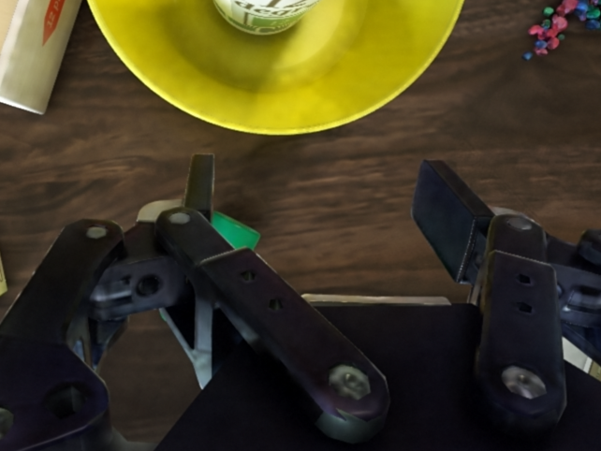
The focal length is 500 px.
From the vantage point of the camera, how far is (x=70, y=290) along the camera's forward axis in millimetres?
90

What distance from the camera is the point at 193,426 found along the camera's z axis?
2.97 inches

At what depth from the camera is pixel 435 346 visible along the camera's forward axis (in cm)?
9.5

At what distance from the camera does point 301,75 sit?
10.67 inches

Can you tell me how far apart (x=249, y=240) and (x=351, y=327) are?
0.163 m

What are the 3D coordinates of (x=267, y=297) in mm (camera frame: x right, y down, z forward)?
(-7, 12, 89)

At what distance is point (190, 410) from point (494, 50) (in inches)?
11.27

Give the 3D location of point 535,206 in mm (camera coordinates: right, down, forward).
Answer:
(133, -14, 311)

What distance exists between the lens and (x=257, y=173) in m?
0.279

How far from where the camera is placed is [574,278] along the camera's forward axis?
0.418 feet

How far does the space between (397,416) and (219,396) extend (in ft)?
0.088

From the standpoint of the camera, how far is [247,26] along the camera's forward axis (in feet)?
0.814

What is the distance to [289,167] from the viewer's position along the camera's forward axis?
0.924 feet

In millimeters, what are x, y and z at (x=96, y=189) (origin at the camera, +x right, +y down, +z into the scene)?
(-115, -21, 263)

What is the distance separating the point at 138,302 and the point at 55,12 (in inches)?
7.25

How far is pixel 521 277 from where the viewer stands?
10.4cm

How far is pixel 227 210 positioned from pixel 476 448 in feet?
0.702
